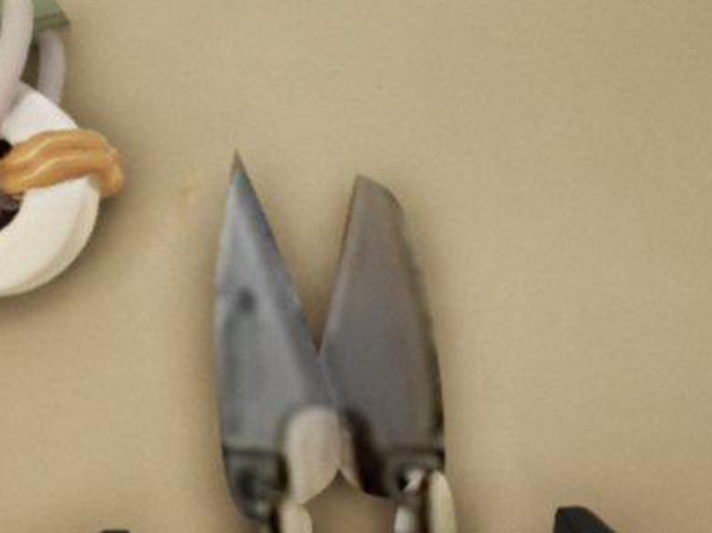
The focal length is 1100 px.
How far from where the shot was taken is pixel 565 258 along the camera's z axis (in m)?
0.134

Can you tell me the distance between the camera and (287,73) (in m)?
0.137

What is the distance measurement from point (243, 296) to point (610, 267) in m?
0.045

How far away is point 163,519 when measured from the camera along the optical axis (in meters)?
0.128

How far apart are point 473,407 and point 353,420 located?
0.015m

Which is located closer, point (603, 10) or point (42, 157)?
point (42, 157)

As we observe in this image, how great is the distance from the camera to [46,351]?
0.131m

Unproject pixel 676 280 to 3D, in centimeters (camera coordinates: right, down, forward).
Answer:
(3.9, 0.2, 13.4)

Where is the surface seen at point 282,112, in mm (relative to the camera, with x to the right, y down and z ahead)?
(-9, -19, 136)

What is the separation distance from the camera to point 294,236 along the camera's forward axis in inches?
5.27

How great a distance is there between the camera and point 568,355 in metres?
0.132

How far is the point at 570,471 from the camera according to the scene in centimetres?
13.0

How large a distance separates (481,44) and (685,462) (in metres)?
0.057

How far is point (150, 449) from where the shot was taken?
129mm

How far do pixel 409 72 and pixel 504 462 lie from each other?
49 mm
